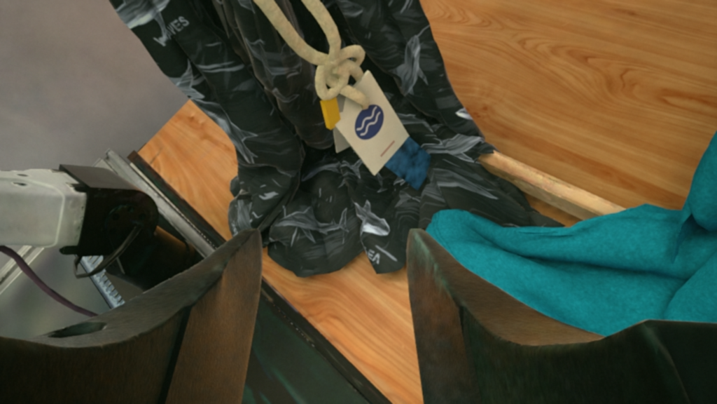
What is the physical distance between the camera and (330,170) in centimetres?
53.5

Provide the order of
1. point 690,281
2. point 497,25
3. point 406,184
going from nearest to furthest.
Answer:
point 690,281 < point 406,184 < point 497,25

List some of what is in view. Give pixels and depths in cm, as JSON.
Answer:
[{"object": "wooden rack", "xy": [557, 189], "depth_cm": 39.5}]

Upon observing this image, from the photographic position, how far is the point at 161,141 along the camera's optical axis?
2.336 ft

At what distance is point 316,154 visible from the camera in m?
0.549

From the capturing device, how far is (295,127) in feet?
1.568

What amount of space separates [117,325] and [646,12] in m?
0.571

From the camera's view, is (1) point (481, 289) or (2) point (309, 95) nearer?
(1) point (481, 289)

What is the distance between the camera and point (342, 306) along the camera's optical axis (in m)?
0.465

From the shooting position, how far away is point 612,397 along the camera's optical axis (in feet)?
0.129

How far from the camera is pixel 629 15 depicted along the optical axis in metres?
0.503

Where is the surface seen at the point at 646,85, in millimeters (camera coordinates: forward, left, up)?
(457, -265, 107)

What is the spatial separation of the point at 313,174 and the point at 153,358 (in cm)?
46.7

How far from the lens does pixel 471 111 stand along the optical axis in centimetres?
52.1

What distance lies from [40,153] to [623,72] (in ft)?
2.408

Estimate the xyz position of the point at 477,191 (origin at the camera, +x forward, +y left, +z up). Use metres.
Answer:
(0.446, -0.107, 0.009)

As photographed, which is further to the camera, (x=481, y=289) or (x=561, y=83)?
(x=561, y=83)

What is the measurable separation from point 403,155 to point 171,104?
0.494 metres
